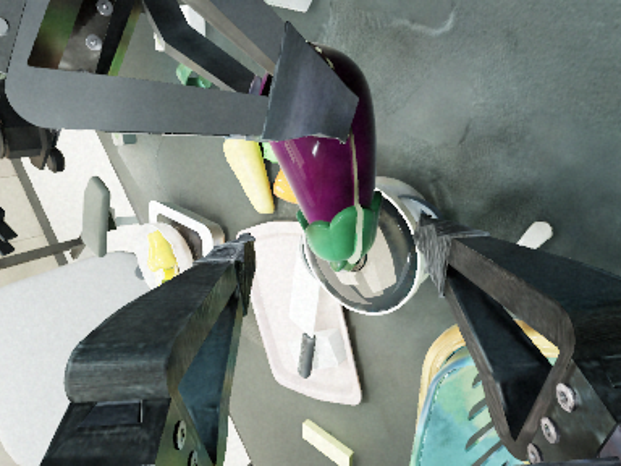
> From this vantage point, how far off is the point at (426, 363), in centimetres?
23.6 cm.
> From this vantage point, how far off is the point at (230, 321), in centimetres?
12.3 cm.
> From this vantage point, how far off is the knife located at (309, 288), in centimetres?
43.5 cm.
